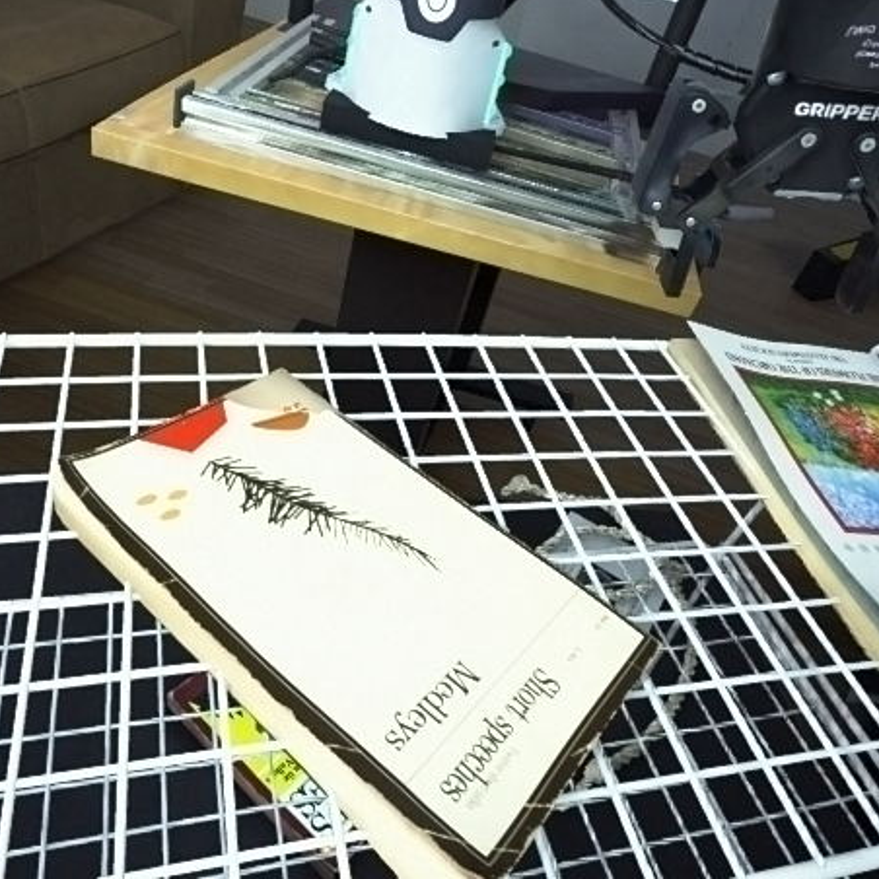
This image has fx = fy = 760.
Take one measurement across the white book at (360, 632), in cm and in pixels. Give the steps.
True size ≈ 17.8 cm
Endpoints: (109, 443), (565, 786)
Apparent size = √((565 - 109)² + (786 - 443)²) = 571 px
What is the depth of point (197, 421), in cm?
28.2
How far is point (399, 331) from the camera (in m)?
0.964
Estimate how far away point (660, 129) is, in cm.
35.1
